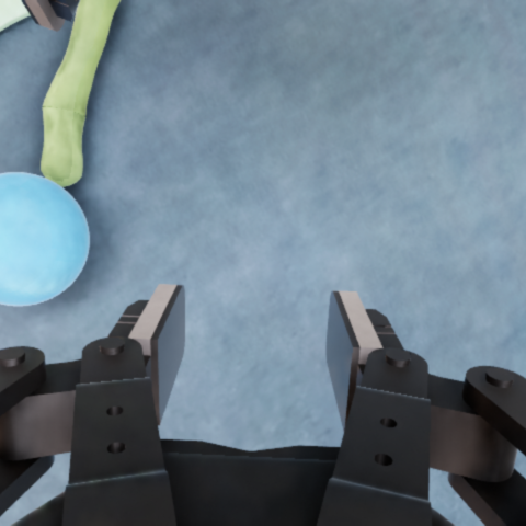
The fingertips would draw even with the blue ball at x=26, y=225 after a forward move of 82mm.
Centering the claw on the blue ball at x=26, y=225 means moving it 98mm to the left and 7mm up.
From the end effector fingertips to the surface at x=438, y=6 it is 217mm.
To be level with the surface at x=91, y=80, the gripper must still advance 151mm.
In the wrist view, the vertical jog that puts the tool tip in line with the surface at x=91, y=80 is 65mm up.
Lining my fingers up with the surface at x=91, y=80 takes a sideways move of 86mm to the left.
